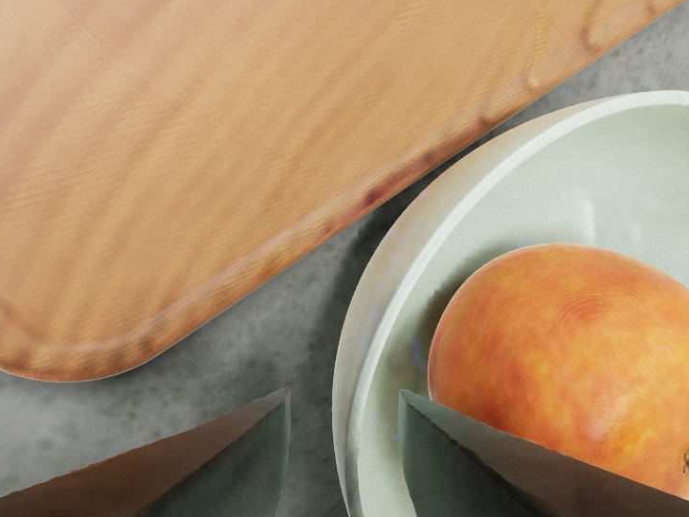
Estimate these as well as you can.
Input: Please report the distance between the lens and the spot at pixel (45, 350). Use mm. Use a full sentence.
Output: Along the camera's viewing axis, the spot at pixel (45, 350) is 120 millimeters out.
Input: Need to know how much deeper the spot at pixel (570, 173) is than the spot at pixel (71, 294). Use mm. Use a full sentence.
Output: Compared with the spot at pixel (71, 294), the spot at pixel (570, 173) is farther from the lens by 48 millimeters.
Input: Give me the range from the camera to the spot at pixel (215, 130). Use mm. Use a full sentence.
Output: The distance from the camera to the spot at pixel (215, 130) comes out to 121 millimeters.
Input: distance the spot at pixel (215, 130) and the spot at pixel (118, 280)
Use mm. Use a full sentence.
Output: From the spot at pixel (215, 130) to the spot at pixel (118, 280) it is 40 millimeters.
